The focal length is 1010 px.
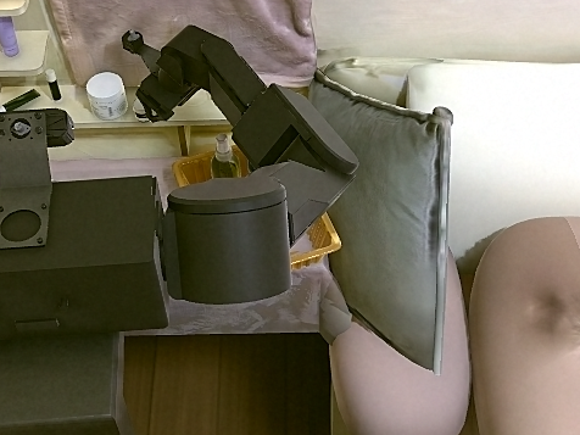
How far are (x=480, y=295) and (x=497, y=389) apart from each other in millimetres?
182

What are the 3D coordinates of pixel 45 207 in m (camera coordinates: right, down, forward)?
(-0.240, -0.010, 0.991)

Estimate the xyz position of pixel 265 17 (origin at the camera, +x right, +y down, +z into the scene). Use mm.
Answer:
(-41, -327, 1656)

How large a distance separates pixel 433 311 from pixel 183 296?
65.5cm

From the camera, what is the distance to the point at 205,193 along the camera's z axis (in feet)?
3.309

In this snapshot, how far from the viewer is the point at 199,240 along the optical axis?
0.980 m

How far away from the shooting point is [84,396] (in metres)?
0.995

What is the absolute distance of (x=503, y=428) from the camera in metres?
1.523

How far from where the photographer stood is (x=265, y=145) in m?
1.380

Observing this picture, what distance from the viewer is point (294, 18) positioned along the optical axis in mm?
1667

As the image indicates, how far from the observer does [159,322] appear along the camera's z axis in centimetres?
103.2

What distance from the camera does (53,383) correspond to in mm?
1005

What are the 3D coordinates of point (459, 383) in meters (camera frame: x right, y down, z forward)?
(0.272, 0.265, 1.628)

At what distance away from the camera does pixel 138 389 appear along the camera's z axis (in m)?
2.365
